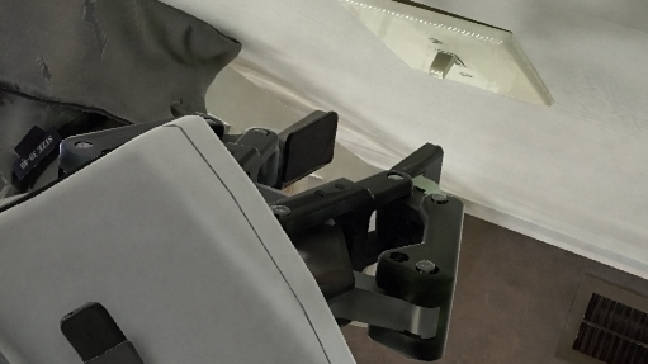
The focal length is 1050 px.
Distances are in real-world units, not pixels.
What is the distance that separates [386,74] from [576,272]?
1.037 meters

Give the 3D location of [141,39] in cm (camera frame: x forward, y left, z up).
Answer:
(71.0, 12.0, 9.4)

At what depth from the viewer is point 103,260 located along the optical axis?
0.193 meters

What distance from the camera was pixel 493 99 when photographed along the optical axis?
58.1 cm

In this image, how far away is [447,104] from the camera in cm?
67.4

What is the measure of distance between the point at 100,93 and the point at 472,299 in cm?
104.9

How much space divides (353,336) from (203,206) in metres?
1.542

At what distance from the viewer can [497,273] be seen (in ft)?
5.391

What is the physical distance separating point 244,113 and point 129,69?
221mm

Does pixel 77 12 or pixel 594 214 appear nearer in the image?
pixel 77 12

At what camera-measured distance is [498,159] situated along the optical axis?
87.8cm

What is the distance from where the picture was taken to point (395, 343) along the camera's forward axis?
0.992 ft

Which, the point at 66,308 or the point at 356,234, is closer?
the point at 66,308

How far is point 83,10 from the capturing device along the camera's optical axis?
2.345 feet

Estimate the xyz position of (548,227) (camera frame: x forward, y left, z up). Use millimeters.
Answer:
(1559, -336, -69)

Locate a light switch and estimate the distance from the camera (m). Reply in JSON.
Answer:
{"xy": [488, 66], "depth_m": 0.461}

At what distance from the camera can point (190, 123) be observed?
0.644ft

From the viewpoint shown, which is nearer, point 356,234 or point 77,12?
point 356,234
